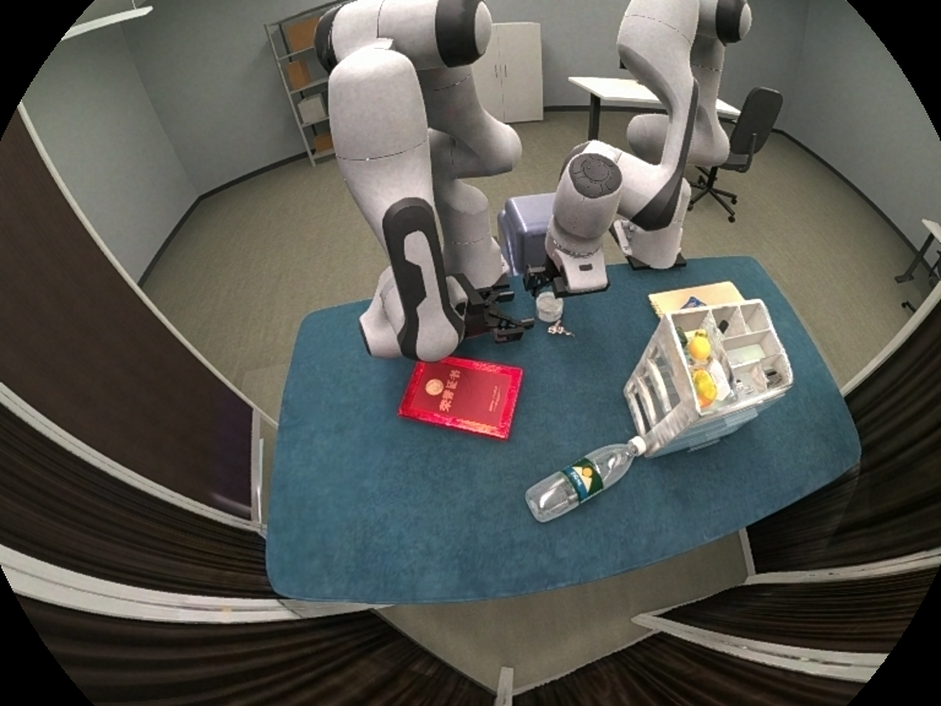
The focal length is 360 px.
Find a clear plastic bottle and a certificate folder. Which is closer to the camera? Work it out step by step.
Clear plastic bottle: at (598, 468), depth: about 51.8 cm
Certificate folder: at (468, 397), depth: about 68.0 cm
Depths: 51.8 < 68.0
Closer to the camera: clear plastic bottle
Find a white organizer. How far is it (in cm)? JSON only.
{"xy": [670, 429], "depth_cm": 47.8}
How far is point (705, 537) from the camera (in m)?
0.470
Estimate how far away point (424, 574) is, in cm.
50.6
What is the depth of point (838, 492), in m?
0.547
